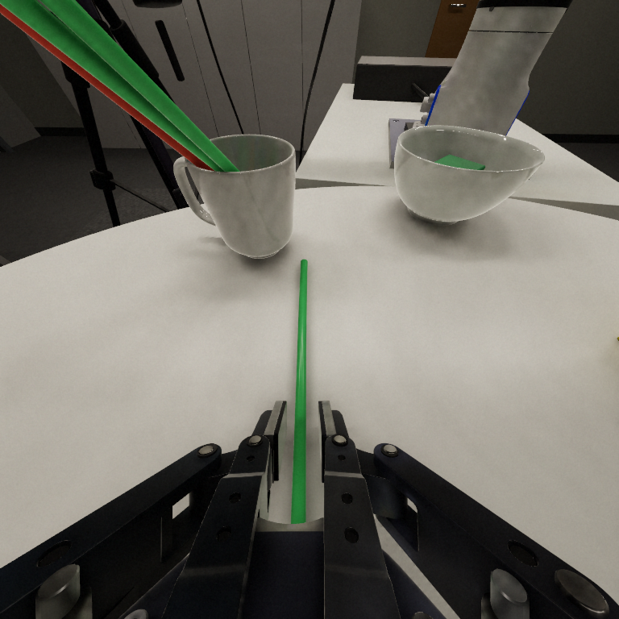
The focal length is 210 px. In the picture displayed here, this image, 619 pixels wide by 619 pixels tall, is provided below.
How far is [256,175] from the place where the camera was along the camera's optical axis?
0.507 feet

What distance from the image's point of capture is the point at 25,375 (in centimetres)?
15.9

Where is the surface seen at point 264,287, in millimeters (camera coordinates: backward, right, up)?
(-215, -47, 23)

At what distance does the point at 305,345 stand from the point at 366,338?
0.176 feet

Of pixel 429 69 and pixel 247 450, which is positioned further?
pixel 429 69

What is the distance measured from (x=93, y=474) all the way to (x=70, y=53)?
20.4cm

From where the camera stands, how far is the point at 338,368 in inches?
6.46

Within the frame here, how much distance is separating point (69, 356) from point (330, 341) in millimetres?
215

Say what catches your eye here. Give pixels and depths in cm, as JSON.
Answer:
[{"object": "white mug", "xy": [267, 222], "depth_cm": 18.9}, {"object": "green straw", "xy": [298, 488], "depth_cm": 11.5}, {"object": "white bowl", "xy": [462, 189], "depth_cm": 21.3}]

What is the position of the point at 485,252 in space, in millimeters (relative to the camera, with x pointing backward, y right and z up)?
(-251, 214, 69)

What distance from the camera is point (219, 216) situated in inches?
7.26

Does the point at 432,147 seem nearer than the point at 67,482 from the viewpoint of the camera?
No

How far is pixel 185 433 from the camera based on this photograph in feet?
0.451

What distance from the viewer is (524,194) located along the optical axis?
0.345 m

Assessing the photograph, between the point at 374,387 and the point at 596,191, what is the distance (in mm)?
550

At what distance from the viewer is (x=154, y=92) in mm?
94

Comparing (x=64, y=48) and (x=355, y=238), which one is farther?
(x=355, y=238)

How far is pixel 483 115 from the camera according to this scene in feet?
1.121
